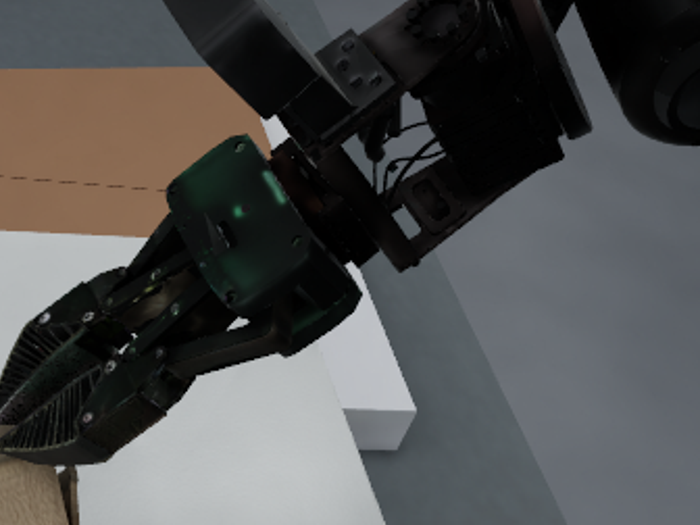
| the point at (501, 409) camera range | 1.95 meters |
| which farther the point at (473, 113) vs the point at (126, 194) | the point at (126, 194) |
| farther of the point at (398, 311) and the point at (471, 180) | the point at (398, 311) |
| camera depth of the point at (596, 507) | 1.85 meters |
| the point at (488, 317) observed depth | 2.11 meters |
| point-to-point distance the point at (473, 113)–the point at (126, 194) | 1.46 meters |
